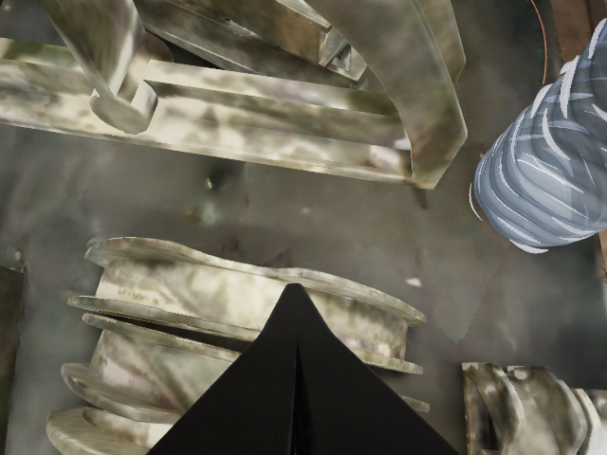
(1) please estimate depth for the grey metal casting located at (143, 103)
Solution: roughly 113 millimetres
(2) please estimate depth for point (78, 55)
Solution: roughly 95 millimetres
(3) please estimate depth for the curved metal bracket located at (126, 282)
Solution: roughly 178 millimetres
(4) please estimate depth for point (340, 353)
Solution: roughly 71 millimetres
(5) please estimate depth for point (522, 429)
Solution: roughly 162 millimetres
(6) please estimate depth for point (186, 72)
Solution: roughly 114 millimetres
